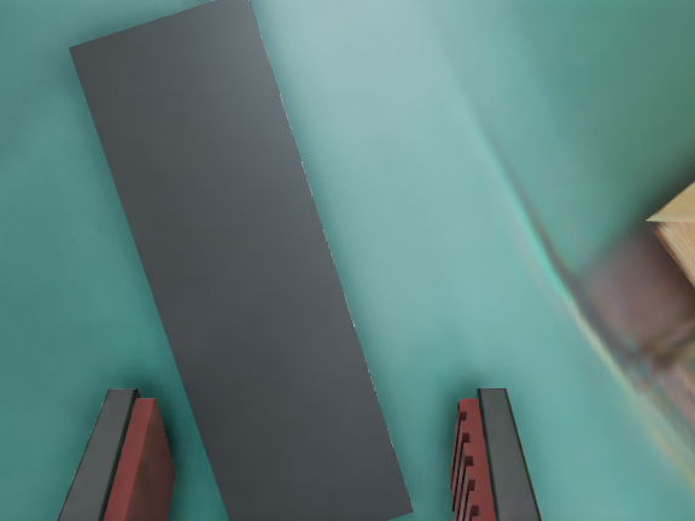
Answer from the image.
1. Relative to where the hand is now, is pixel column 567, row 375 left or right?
right
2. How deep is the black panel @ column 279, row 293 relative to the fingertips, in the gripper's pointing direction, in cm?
1.8 cm
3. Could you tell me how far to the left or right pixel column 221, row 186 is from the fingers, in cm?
1.5 cm to the left
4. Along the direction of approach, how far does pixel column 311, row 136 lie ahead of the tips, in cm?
3.7 cm
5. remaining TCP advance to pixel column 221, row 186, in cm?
2.9 cm
